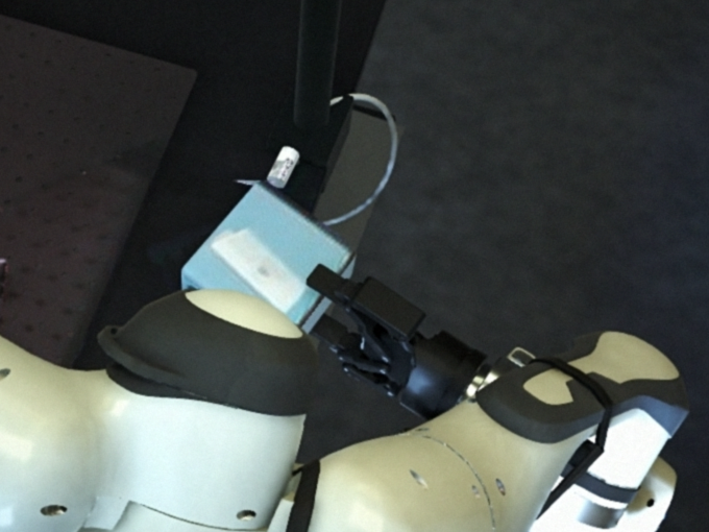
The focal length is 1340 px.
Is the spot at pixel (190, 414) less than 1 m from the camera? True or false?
true
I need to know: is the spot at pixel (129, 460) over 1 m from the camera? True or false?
false
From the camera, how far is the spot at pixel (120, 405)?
The camera is separated from the spot at pixel (120, 405) by 0.679 m.
